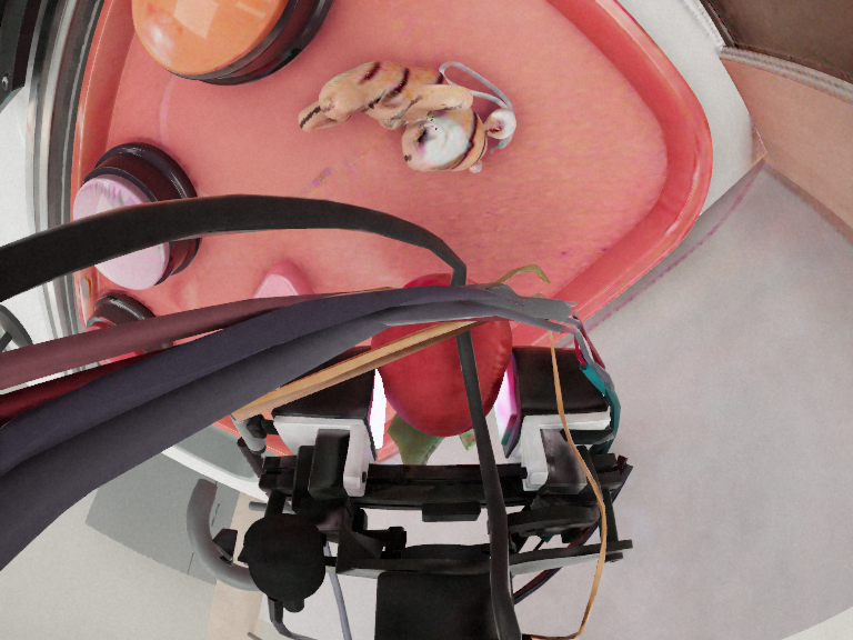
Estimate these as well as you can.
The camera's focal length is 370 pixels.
Operator: Would you say the tiger plush at [402, 87] is less than 20 cm from the gripper's fingertips?
Robot: Yes.
